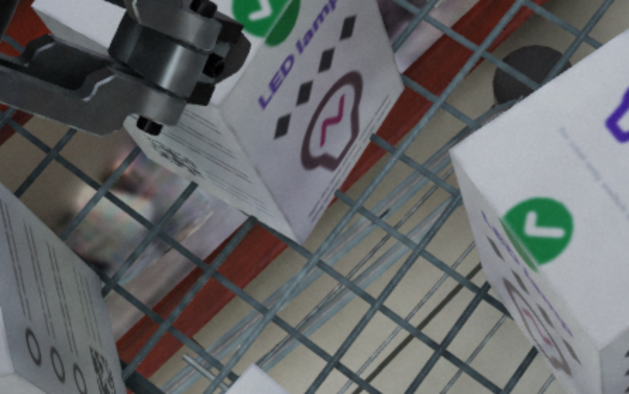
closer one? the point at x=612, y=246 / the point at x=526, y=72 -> point at x=612, y=246
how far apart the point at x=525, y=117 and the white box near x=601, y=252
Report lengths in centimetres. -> 4.1
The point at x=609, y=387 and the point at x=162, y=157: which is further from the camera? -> point at x=162, y=157
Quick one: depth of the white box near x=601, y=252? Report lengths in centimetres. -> 39.6
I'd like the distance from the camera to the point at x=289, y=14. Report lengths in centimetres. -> 43.9
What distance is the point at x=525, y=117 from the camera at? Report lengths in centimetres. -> 41.2
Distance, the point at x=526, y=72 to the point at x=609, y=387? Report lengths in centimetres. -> 50.3
